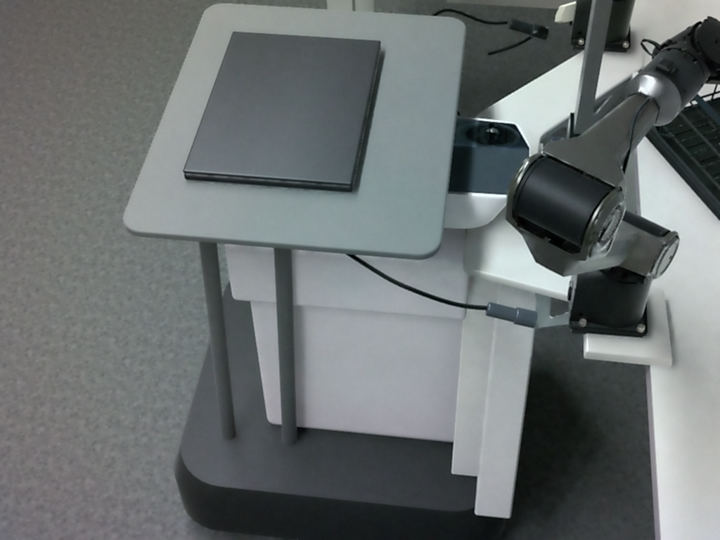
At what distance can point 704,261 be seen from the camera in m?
1.443

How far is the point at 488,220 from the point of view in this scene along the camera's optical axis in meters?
1.565

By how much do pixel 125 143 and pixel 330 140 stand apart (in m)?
1.399

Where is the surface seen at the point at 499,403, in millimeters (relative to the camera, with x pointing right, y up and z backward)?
(215, -205, -1675)

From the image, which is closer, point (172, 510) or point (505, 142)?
point (505, 142)

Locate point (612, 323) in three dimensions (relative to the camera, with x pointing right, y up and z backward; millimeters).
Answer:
(307, -65, -1325)

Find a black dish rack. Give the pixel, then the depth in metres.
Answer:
(711, 112), 1.458 metres

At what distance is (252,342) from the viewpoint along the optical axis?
2.084m

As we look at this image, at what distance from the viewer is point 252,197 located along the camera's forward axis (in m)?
1.450

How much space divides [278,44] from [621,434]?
105.1cm

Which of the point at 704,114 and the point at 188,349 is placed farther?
the point at 188,349

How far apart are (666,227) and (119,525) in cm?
115.9

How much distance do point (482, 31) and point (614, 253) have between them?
2015 millimetres

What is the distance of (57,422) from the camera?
2.197 meters

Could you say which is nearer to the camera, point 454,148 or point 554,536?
point 454,148

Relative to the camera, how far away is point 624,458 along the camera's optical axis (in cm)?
211.4

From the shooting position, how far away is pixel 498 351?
162.0 cm

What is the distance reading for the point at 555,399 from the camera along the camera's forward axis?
221.1 centimetres
